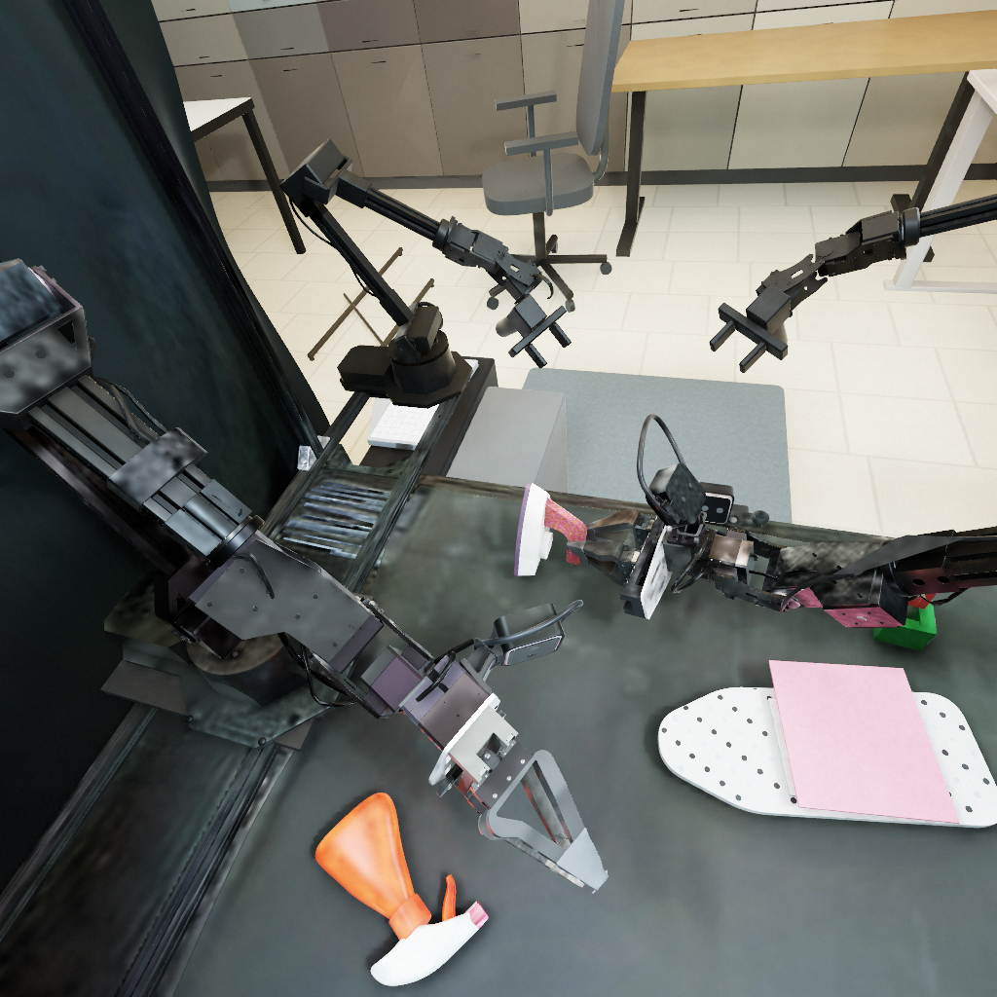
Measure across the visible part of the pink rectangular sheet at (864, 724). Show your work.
Physical size ≈ 13.5 cm
Edge pixels: (859, 813), (868, 666)
Size in pixels = sqrt((868 - 859)^2 + (813 - 666)^2) = 147 px
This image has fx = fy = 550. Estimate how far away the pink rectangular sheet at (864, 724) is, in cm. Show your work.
Distance = focal length * physical size / size in pixels = 550 * 13.5 / 147 = 50.5 cm
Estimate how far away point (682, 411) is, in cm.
197.0
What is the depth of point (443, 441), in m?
1.266
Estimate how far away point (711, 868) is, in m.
0.480
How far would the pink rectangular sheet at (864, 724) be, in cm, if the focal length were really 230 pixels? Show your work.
Distance = focal length * physical size / size in pixels = 230 * 13.5 / 147 = 21.1 cm
